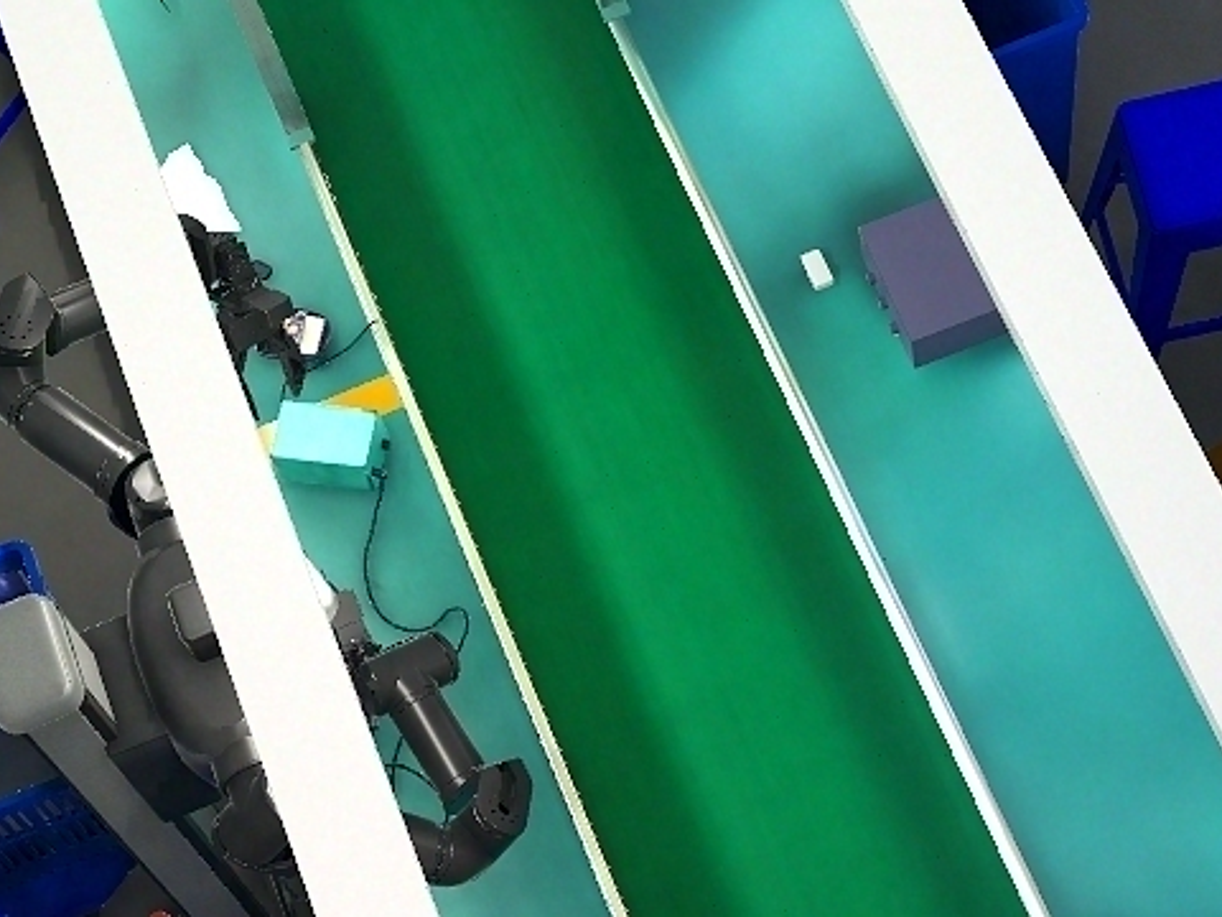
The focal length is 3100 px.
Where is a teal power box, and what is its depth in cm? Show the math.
Position in the image: (311, 447)
Opposite edges: (272, 438), (386, 452)
Size in the image = √((386 - 272)² + (452 - 438)²) = 115 px
Real size ≈ 17.2 cm
Depth = focal length · real size / size in the image = 3100 · 17.2 / 115 = 463.7 cm
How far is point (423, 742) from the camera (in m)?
4.041
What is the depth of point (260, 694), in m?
3.420
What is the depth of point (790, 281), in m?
4.680
